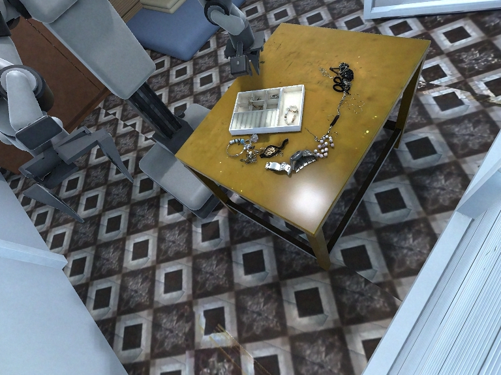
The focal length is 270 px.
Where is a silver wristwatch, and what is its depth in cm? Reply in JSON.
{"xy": [295, 161], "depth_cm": 68.3}
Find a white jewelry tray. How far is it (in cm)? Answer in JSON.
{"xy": [259, 123], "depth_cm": 78.9}
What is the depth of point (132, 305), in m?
1.235
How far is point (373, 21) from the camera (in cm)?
157.7
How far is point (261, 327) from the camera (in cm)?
102.2
